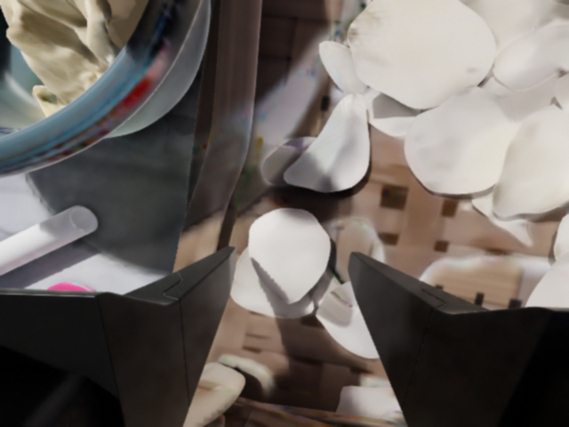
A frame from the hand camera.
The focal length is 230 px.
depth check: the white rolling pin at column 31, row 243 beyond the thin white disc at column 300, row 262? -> Yes
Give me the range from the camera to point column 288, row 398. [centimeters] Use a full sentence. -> From the viewpoint of this photo, point column 288, row 398 is 13.2 centimeters away.
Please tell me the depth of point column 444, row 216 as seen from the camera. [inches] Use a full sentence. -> The depth of point column 444, row 216 is 4.9 inches.
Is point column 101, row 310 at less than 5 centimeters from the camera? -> Yes
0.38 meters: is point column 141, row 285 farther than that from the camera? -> No
